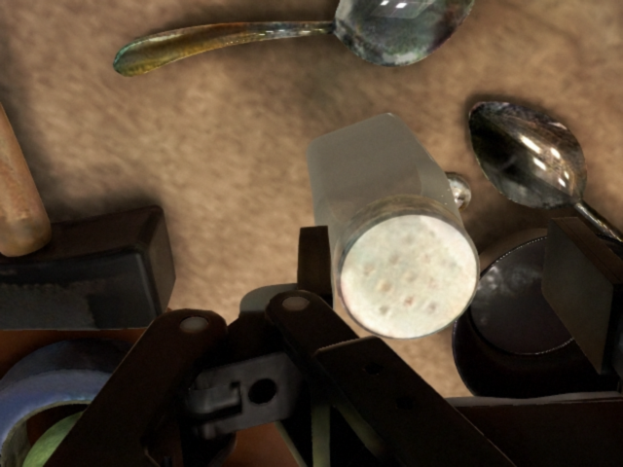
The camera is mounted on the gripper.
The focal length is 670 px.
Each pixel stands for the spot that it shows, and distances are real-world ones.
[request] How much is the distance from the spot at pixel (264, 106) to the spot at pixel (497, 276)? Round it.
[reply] 13 cm
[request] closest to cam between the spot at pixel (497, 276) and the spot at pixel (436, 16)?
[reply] the spot at pixel (436, 16)
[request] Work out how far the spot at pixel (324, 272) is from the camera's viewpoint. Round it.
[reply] 14 cm
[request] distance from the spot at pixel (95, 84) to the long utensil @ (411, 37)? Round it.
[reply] 13 cm
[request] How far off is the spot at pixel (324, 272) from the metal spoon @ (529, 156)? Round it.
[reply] 17 cm
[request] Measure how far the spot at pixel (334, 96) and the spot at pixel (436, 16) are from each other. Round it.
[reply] 5 cm
